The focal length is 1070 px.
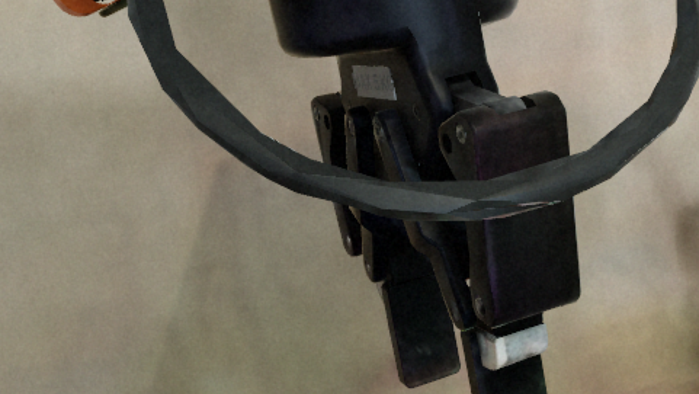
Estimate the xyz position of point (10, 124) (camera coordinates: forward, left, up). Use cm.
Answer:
(62.1, 19.2, 4.2)

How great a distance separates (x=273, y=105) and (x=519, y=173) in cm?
50.2

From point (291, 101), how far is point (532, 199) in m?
0.506

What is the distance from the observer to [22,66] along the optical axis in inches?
24.41

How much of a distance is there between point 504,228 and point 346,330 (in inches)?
15.67

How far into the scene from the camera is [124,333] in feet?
2.093

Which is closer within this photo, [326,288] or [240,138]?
[240,138]

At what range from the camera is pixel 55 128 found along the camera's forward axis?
62.5 cm

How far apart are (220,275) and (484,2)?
381 mm

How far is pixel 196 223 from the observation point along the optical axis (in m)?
0.640

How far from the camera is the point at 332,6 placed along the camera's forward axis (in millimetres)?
292

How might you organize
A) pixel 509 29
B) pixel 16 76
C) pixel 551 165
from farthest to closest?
pixel 509 29 > pixel 16 76 > pixel 551 165

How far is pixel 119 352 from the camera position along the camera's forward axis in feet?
2.094

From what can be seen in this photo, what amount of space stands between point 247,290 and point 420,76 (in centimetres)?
37.7

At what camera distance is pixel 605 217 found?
2.226 feet

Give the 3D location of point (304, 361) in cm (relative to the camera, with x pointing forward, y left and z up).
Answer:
(65.5, 2.7, -10.0)

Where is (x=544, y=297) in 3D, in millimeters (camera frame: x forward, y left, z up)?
(279, -51, -26)

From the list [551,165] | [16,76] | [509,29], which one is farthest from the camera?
[509,29]

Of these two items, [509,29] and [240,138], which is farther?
[509,29]

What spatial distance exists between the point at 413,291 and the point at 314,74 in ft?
0.983

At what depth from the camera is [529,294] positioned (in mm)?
277

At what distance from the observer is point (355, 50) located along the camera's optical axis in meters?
0.295

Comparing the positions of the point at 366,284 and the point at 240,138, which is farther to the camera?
the point at 366,284
